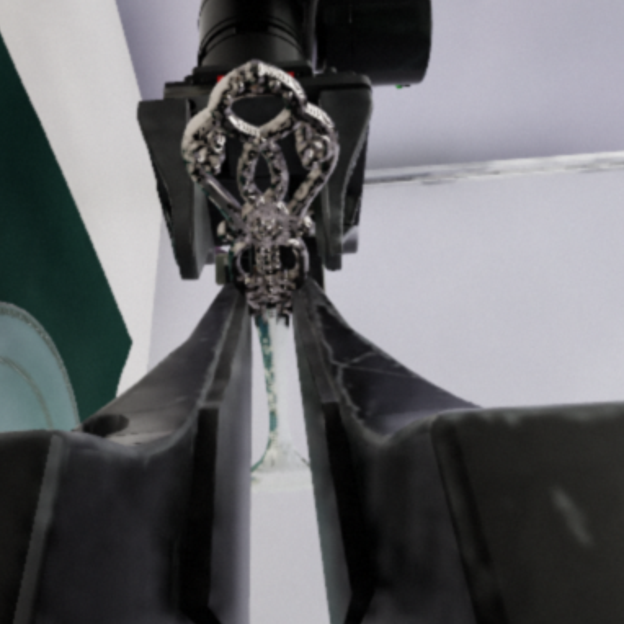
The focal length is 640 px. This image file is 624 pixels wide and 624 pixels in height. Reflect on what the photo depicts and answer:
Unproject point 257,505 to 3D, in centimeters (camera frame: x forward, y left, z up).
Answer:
(66.2, 5.6, -19.3)

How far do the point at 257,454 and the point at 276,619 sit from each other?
15.8cm

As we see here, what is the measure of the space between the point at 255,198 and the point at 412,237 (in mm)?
778

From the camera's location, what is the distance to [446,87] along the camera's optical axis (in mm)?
817

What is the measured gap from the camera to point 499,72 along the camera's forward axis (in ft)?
2.647

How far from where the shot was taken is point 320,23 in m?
0.320

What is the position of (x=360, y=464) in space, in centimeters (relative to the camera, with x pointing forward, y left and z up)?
(6.8, -0.5, -1.6)

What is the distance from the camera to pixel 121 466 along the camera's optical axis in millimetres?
46

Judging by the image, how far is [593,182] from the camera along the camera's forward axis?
92.5 cm

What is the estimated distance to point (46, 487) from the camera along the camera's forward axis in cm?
3.3

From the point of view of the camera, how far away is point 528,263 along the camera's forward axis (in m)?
0.839

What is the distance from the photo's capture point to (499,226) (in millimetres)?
879

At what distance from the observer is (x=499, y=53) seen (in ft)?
2.574

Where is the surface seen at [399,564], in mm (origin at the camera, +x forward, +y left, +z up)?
(51, -7, -19)

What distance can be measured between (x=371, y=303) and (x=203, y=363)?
0.716 meters

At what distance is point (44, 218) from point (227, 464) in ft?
1.177

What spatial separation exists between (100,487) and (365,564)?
0.038 m

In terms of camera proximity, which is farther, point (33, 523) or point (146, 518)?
point (146, 518)
